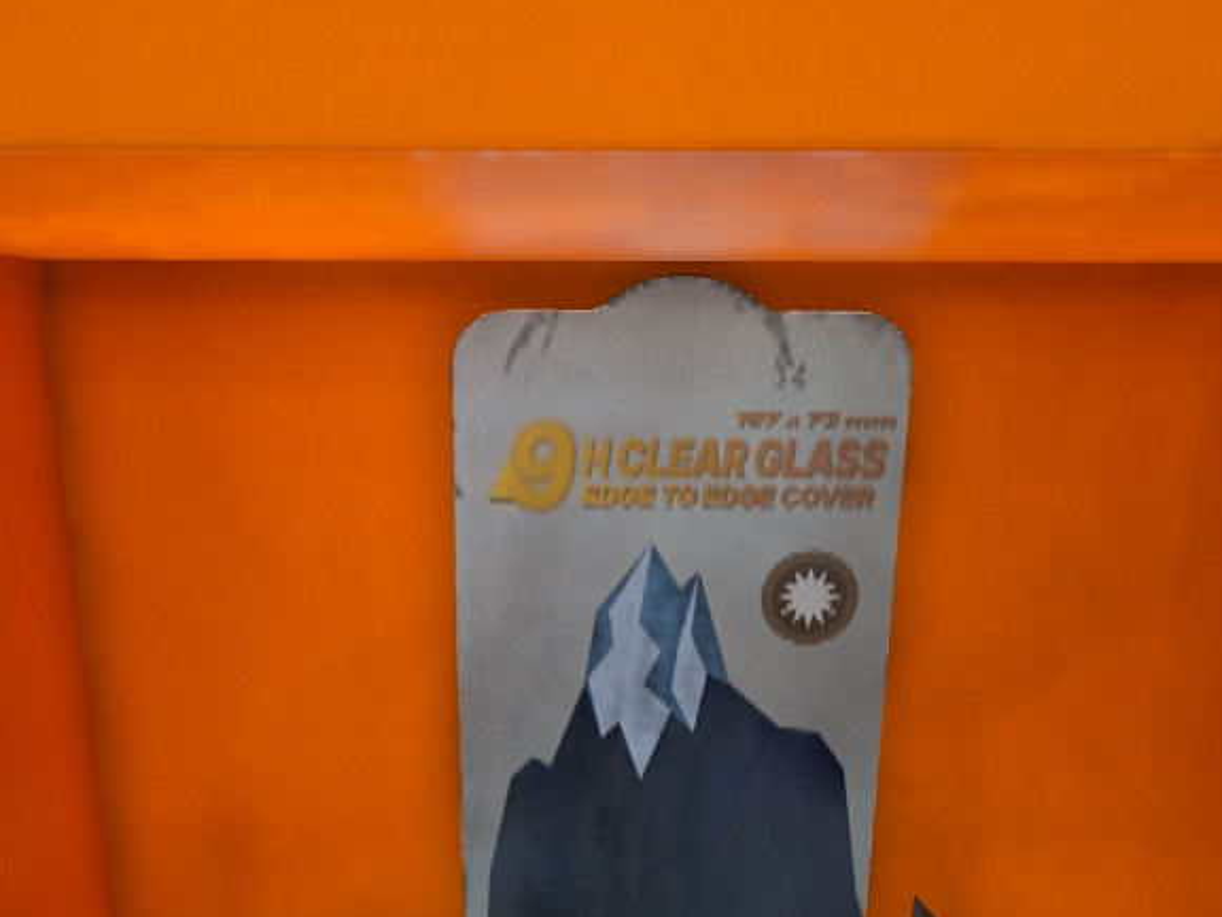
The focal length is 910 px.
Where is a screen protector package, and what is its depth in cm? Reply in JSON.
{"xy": [679, 856], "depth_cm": 16.6}
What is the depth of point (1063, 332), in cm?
14.8
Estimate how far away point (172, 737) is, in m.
0.164
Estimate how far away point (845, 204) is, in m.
0.079
